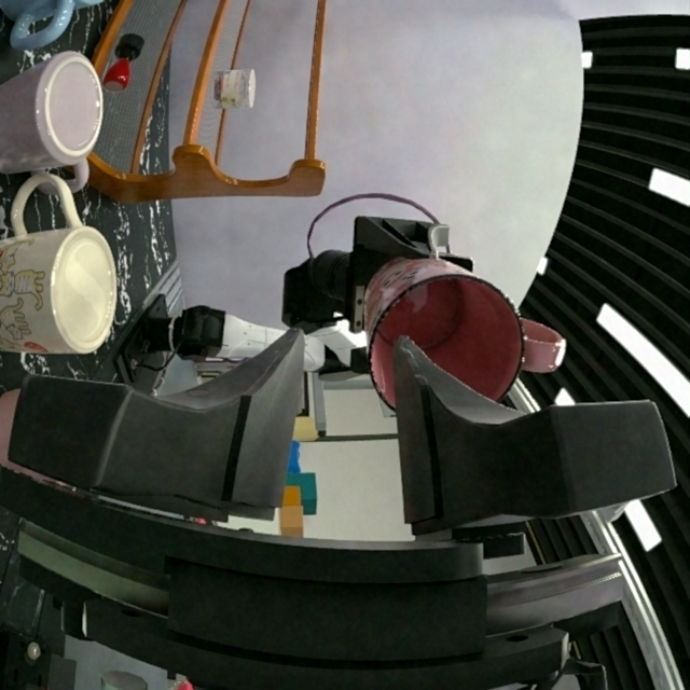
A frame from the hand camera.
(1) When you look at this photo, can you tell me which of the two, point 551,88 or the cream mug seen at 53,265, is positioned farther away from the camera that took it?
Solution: Point 551,88 is deeper.
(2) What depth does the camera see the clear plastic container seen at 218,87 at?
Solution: It's about 13.1 inches away.
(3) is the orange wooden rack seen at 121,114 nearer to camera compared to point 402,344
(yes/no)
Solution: no
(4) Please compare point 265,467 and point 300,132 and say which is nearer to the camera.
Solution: Point 265,467 is in front.
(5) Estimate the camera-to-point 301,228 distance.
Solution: 28.6 inches, roughly.
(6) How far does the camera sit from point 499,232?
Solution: Looks like 29.3 inches.
